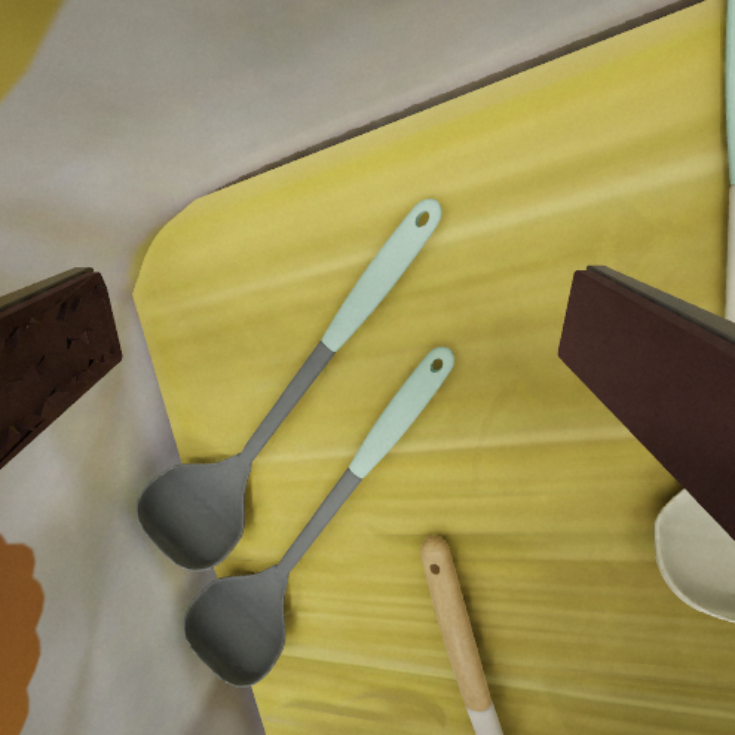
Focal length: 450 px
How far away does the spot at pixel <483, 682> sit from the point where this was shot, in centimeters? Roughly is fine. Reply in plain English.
The estimated depth of the spot at pixel <483, 682> from the camera is 31 centimeters.

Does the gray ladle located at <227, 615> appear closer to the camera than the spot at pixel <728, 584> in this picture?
no

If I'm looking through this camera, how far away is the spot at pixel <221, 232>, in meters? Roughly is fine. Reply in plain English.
The camera is separated from the spot at pixel <221, 232> by 0.31 meters.

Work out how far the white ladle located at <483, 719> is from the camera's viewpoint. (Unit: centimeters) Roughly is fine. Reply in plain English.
The estimated depth of the white ladle located at <483, 719> from the camera is 31 centimeters.

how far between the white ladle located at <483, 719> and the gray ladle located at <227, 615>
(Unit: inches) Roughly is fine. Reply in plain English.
The real-world distance between the white ladle located at <483, 719> and the gray ladle located at <227, 615> is approximately 9 inches.

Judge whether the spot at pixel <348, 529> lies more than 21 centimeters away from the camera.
yes

